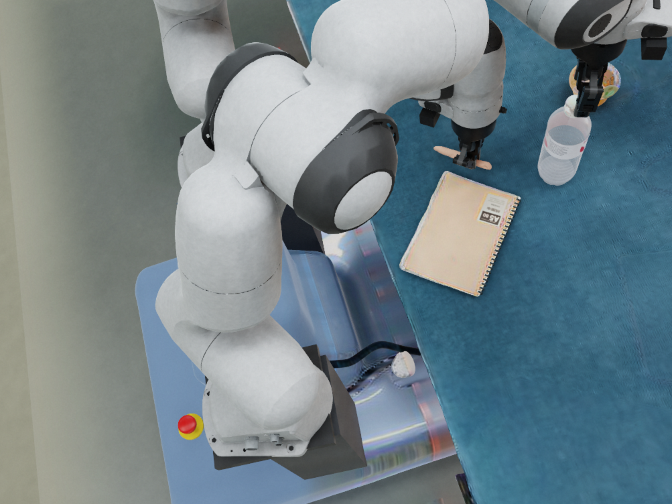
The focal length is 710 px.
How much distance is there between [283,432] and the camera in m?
1.10

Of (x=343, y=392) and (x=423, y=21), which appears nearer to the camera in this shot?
(x=423, y=21)

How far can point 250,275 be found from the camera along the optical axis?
698mm

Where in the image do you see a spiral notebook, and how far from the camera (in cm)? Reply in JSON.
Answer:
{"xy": [440, 247], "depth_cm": 127.8}

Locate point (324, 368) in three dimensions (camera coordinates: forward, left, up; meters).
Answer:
(1.229, 0.020, -0.203)

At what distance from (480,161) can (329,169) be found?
753 mm

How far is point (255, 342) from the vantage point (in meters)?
0.84

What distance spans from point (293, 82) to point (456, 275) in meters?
0.68

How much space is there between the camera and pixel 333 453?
1323 mm

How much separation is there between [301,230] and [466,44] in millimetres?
952

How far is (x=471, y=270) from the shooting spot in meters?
1.25

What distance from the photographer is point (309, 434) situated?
1148 millimetres

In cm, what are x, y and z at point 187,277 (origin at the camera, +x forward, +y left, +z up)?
(71.5, 15.0, -2.5)

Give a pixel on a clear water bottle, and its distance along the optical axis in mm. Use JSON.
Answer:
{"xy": [561, 136], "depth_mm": 1146}

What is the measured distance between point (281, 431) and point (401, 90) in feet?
2.08

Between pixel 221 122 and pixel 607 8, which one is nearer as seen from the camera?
pixel 221 122

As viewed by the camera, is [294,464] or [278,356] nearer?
[278,356]

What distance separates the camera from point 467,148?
1200 mm

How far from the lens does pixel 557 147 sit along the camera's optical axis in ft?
3.86
